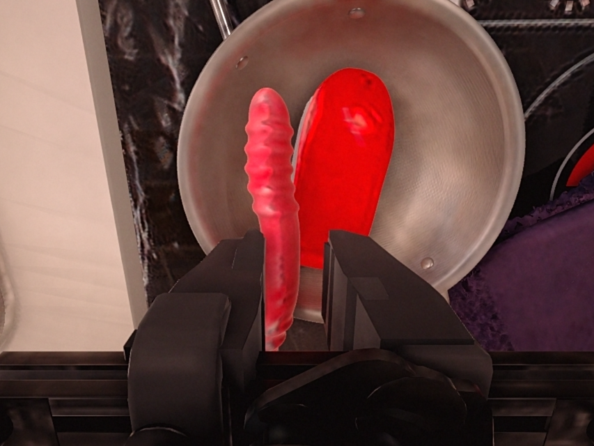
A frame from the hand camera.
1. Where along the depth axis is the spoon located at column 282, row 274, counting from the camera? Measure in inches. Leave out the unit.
4.0
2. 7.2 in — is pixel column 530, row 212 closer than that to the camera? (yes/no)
yes
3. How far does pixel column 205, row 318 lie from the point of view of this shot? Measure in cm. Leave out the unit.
5.3
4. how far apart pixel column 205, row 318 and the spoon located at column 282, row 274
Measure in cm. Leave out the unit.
5.0
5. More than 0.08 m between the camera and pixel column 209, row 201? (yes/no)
yes
